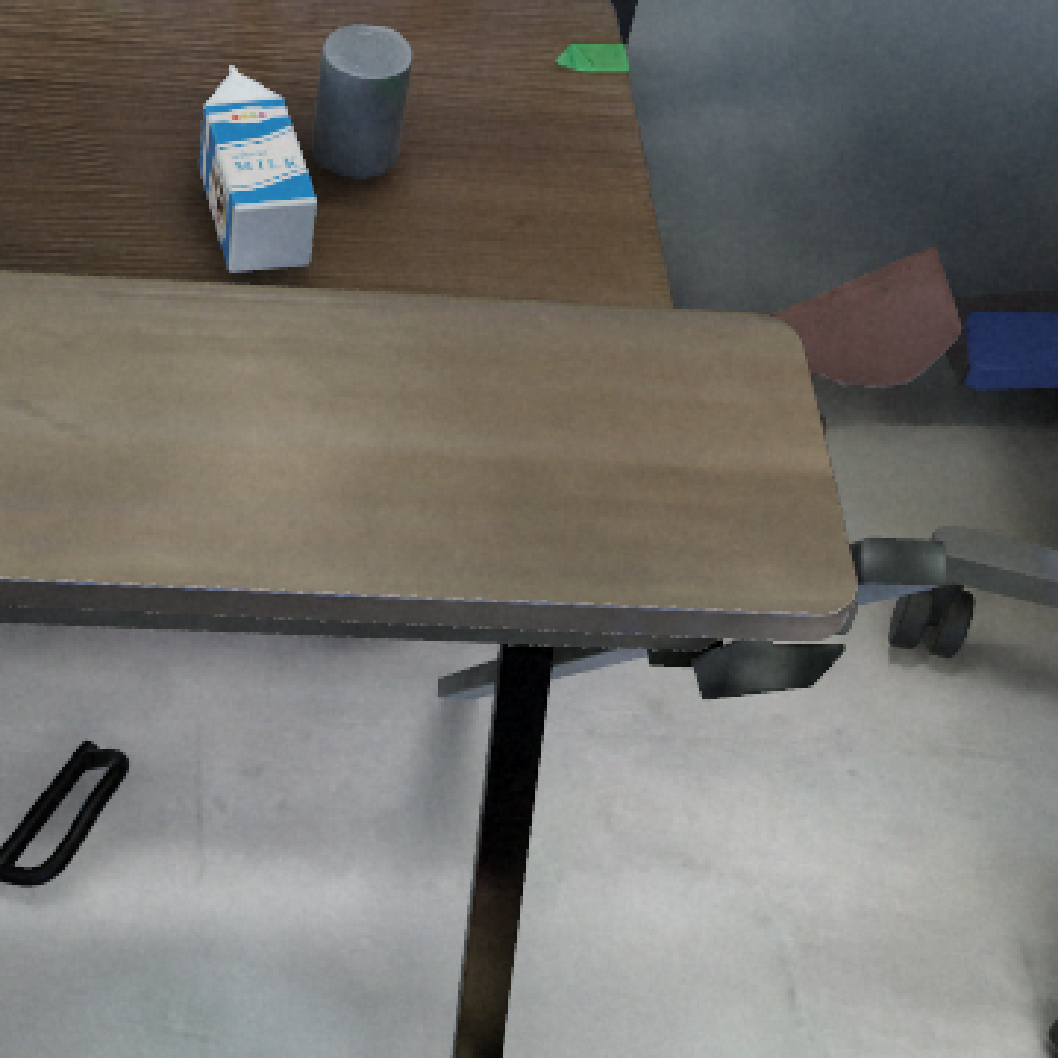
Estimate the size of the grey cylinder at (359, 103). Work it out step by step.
Real span ~ 7.3 cm
Endpoints: (349, 179), (371, 27)
Span in the image = sqrt((371 - 349)**2 + (179 - 27)**2) = 154 px
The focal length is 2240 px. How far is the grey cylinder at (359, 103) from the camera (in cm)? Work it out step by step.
Depth = focal length * real span / span in the image = 2240 * 7.3 / 154 = 106.2 cm
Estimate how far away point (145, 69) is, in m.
1.14
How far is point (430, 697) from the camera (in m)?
1.78
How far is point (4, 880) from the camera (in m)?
1.62
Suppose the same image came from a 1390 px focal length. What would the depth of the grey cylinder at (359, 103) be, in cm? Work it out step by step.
Depth = focal length * real span / span in the image = 1390 * 7.3 / 154 = 65.9 cm
